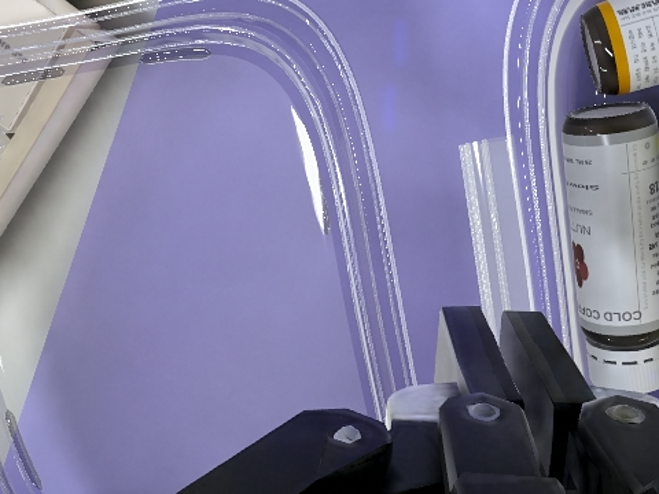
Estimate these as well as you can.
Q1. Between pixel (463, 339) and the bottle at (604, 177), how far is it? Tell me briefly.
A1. The bottle at (604, 177) and pixel (463, 339) are 10.6 cm apart.

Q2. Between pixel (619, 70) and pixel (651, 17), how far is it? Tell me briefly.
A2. Pixel (651, 17) and pixel (619, 70) are 1.4 cm apart.

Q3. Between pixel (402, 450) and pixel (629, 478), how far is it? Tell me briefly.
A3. Pixel (629, 478) and pixel (402, 450) are 2.9 cm apart.

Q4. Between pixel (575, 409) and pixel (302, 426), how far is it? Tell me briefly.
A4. Pixel (302, 426) and pixel (575, 409) are 4.0 cm apart.

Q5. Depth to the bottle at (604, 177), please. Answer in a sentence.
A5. From the look of it, the bottle at (604, 177) is 24.0 cm from the camera.

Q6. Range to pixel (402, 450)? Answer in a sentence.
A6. From the look of it, pixel (402, 450) is 12.4 cm from the camera.

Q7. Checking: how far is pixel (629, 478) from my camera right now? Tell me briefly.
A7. Pixel (629, 478) has a depth from the camera of 11.0 cm.

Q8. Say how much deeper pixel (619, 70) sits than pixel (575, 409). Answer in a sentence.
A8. Pixel (619, 70) is farther from the camera than pixel (575, 409) by 10.0 cm.

